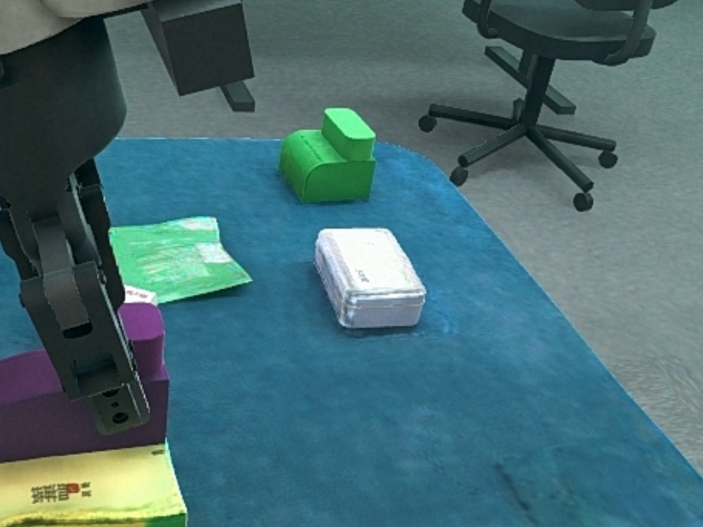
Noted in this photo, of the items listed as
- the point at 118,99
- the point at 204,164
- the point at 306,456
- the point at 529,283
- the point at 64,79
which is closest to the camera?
the point at 64,79

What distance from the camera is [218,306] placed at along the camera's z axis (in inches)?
24.14

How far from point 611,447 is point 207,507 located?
258 millimetres

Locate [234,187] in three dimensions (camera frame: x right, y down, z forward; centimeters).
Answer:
(-10.2, -6.6, 76.0)

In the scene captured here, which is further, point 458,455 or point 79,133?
point 458,455

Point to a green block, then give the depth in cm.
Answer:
(346, 166), 75.5 cm

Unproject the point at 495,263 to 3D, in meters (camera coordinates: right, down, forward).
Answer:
(0.118, 0.000, 0.726)

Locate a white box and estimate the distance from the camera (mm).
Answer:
(387, 291), 612 mm

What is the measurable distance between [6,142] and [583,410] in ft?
1.406

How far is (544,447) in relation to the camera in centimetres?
54.9

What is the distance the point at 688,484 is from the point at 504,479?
0.118 metres

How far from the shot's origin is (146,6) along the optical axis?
0.292m

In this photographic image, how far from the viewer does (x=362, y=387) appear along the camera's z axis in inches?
22.33

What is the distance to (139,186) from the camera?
0.736 meters

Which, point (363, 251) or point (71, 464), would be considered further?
point (363, 251)

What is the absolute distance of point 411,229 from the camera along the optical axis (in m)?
0.750

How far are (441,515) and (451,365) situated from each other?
13.5 centimetres

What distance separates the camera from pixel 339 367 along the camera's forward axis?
0.580m

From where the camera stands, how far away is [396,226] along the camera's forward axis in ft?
2.462
